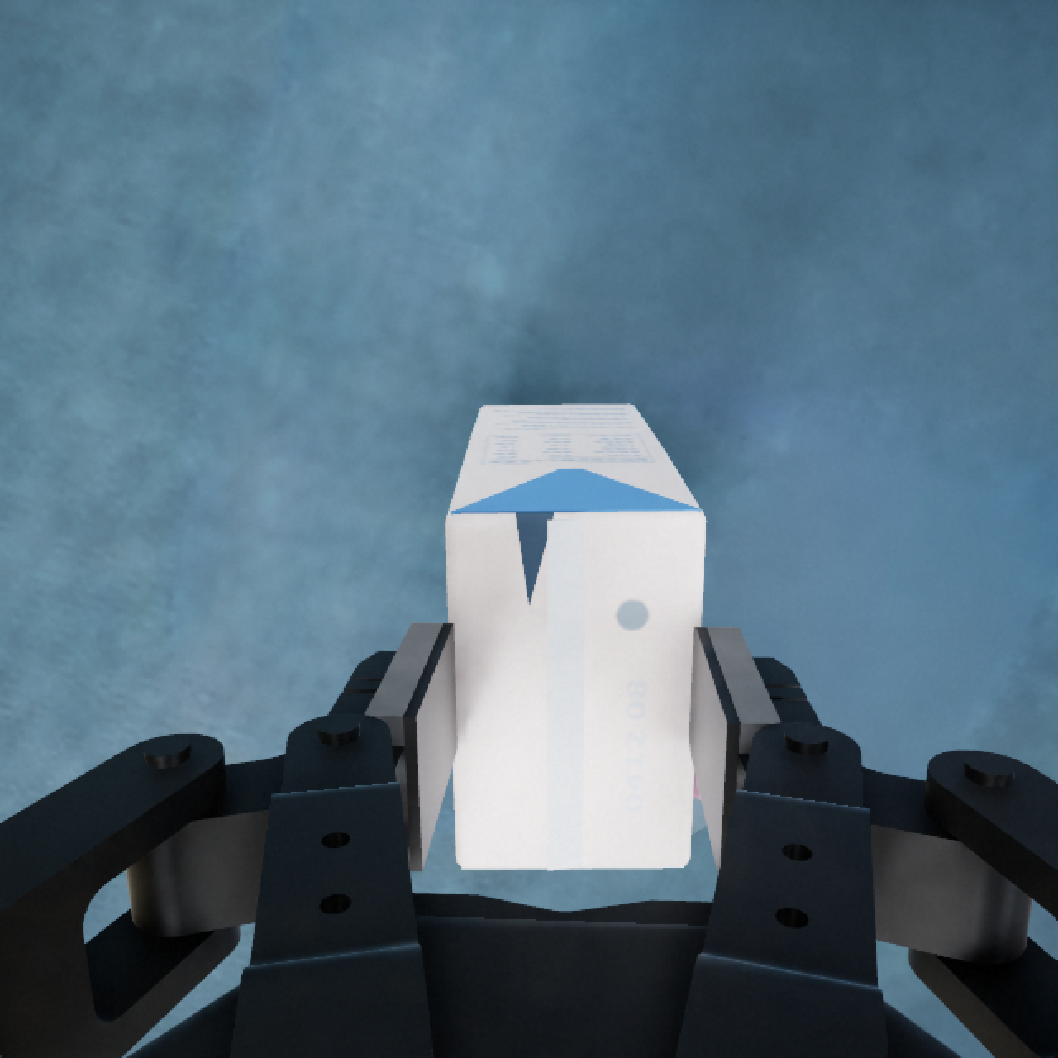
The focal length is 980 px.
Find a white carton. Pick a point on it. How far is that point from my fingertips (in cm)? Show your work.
Where the fingertips would meet: pixel (573, 695), depth ~ 15.3 cm
White carton: pixel (538, 733), depth ~ 15.9 cm
Ahead = object depth - fingertip depth = 15.9 - 15.3 = 0.6 cm
Right of the fingertips ~ -0.6 cm
Down from the fingertips ~ 0.7 cm
Straight-line distance = sqrt(ahead**2 + right**2 + down**2) = sqrt(0.6**2 + (-0.6)**2 + 0.7**2) = 1.1 cm
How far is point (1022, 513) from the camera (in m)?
0.279
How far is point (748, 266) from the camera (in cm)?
26.5
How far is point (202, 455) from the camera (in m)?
0.287
